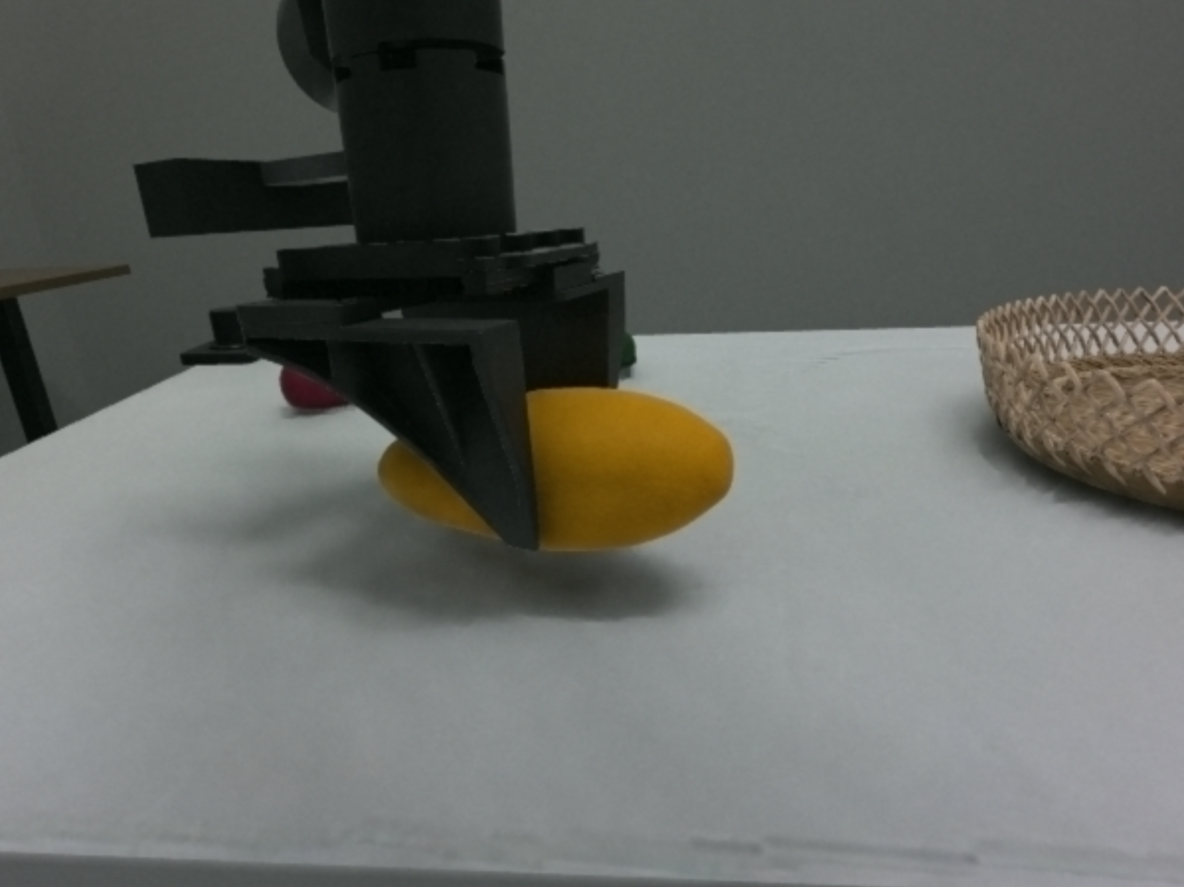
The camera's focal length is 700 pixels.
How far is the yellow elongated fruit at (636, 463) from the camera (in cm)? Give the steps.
Actual size ≈ 6.5 cm
Edges: (533, 473), (733, 455)
Apparent size = sqrt((733 - 533)^2 + (473 - 455)^2) = 201 px
Distance = focal length * actual size / apparent size = 700 * 6.5 / 201 = 22.6 cm
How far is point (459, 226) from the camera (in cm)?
22.3
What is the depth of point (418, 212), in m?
0.220
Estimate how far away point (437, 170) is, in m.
0.216
